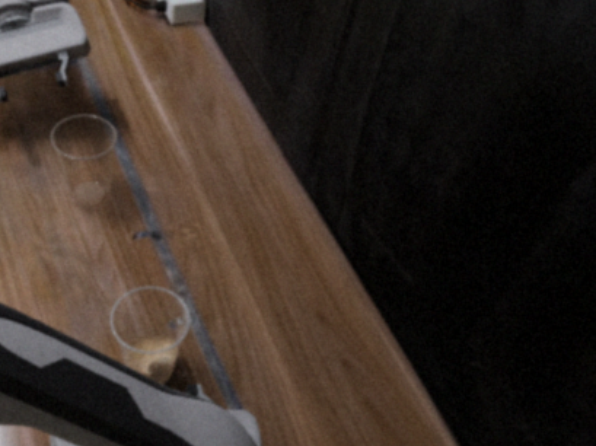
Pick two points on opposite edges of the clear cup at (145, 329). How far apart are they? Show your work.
Actual size ≈ 9.0 cm
Edge pixels: (110, 315), (180, 343)
Apparent size = sqrt((180 - 110)^2 + (343 - 315)^2) = 75 px
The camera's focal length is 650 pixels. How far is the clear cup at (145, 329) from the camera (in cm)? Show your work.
Distance = focal length * actual size / apparent size = 650 * 9.0 / 75 = 78.0 cm
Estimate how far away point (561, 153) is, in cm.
62.5
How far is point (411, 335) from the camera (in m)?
0.93
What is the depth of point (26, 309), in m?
0.91
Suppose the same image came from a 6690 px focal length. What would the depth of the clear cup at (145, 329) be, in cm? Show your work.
Distance = focal length * actual size / apparent size = 6690 * 9.0 / 75 = 802.8 cm
